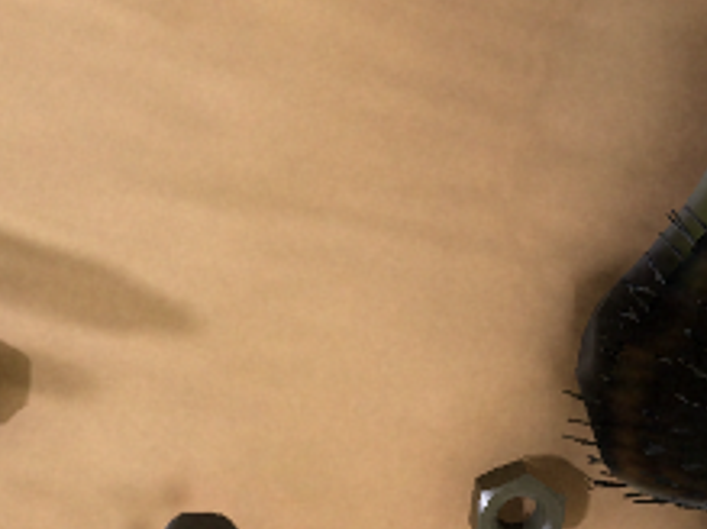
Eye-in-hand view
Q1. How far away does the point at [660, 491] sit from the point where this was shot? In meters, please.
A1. 0.158 m.

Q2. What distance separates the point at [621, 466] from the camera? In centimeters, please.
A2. 15.8 cm.

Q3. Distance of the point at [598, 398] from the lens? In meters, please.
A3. 0.157 m.

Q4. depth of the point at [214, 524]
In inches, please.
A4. 4.4 in.

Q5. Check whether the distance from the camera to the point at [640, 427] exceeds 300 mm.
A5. Nope.

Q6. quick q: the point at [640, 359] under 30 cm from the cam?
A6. Yep.

